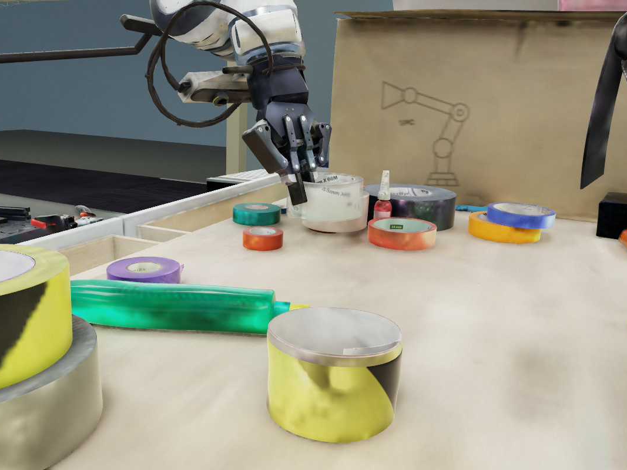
* **Euclidean the point at <427, 128>–the blue tape roll at <535, 221>:** 31.5 centimeters
* **nearest to cam (the yellow black tape roll at <351, 375>|the orange tape roll at <485, 228>):** The yellow black tape roll
* **d(the teal tape roll at <251, 216>, the green cylinder at <203, 312>):** 38.0 centimeters
* **the yellow black tape roll at <351, 375>–the orange tape roll at <485, 228> distance:** 53.9 centimeters
